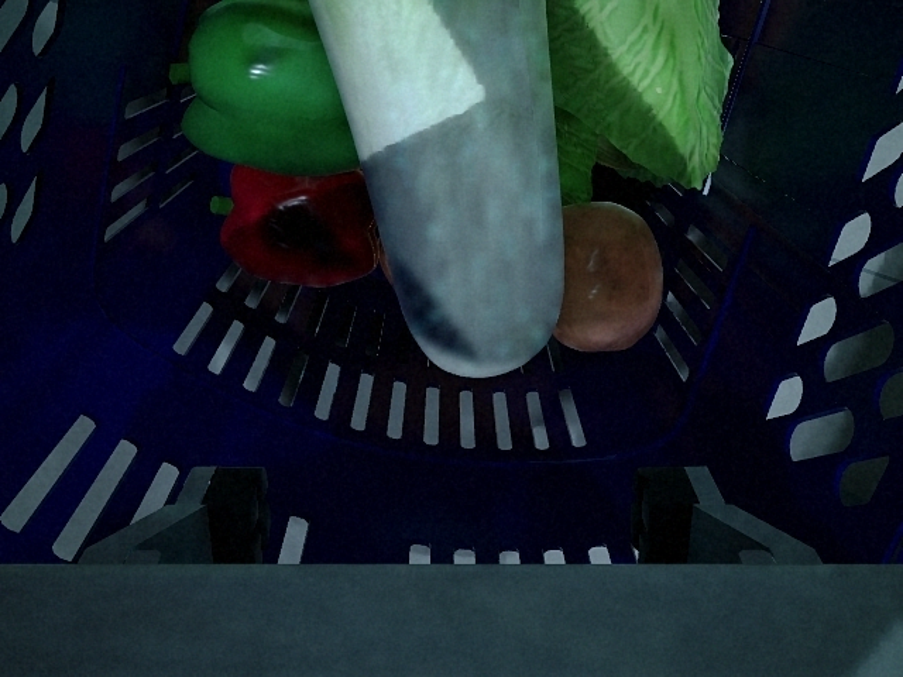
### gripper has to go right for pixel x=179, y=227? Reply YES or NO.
NO.

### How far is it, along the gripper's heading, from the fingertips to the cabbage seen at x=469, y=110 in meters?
0.139

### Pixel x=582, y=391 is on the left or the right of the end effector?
right

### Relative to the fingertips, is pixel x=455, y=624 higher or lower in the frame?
Lower.

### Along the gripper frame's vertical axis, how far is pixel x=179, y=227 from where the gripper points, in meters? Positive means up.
-0.015

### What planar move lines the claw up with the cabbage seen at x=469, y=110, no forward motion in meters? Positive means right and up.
(0.006, 0.057)

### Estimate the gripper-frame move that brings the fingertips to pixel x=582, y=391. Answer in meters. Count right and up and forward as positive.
(0.058, -0.080, 0.217)

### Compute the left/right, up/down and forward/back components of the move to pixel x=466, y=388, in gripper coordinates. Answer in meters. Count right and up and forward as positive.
(0.007, -0.081, 0.222)

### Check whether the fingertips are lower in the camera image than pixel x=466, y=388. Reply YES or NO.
YES.

